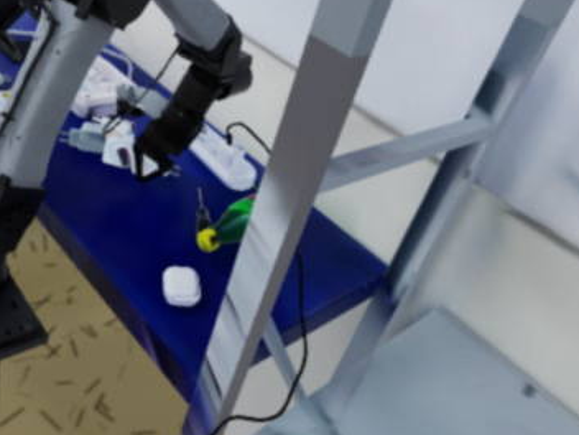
Identify the one closer to the camera: the point at x=86, y=17 or the point at x=114, y=83.
the point at x=86, y=17
Looking at this photo, what's the depth of the point at x=222, y=422?
68 cm
Camera-to-point at x=38, y=198 range?
65 cm
Can you estimate how far the point at x=38, y=198 is from the point at x=114, y=83?
53 cm
Estimate the camera's range to the point at x=185, y=40.
81 cm
Could you work out the distance between the point at x=148, y=180 and the point at x=222, y=422?
41 cm
